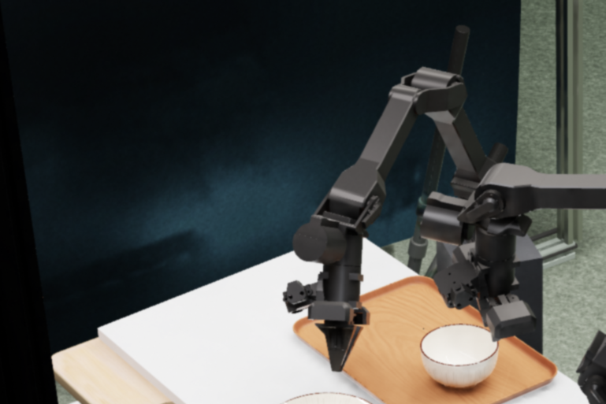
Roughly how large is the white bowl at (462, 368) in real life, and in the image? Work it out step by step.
Real size ≈ 11.1 cm
Opposite edges: (421, 357), (497, 357)
Size in the image = 497 - 421 = 76 px
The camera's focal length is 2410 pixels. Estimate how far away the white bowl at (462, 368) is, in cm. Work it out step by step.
Depth = focal length · real size / size in the image = 2410 · 11.1 / 76 = 352.0 cm
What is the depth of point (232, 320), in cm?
383.9
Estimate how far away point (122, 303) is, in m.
4.960
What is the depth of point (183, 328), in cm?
383.1
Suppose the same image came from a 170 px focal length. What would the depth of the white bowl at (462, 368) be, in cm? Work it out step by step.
Depth = focal length · real size / size in the image = 170 · 11.1 / 76 = 24.8 cm
